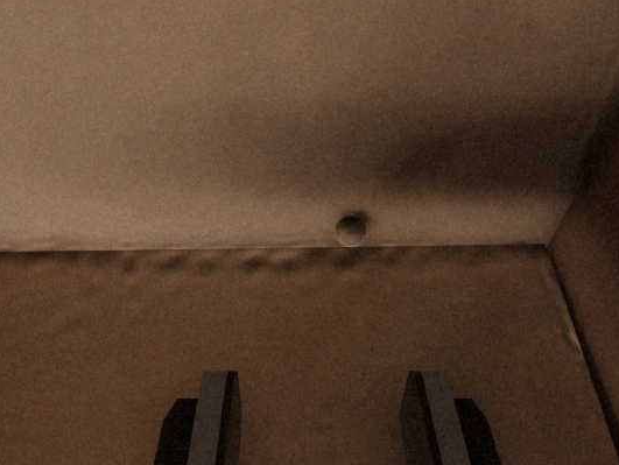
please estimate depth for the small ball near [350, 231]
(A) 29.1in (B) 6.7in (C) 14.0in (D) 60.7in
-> (B)
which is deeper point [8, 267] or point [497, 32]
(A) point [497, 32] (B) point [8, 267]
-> (B)
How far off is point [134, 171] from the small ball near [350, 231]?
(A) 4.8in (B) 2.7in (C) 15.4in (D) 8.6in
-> (B)
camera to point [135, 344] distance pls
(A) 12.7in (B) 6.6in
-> (B)
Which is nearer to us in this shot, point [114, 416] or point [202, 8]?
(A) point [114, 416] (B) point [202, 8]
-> (B)
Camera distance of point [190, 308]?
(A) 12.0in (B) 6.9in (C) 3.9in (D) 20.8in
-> (B)
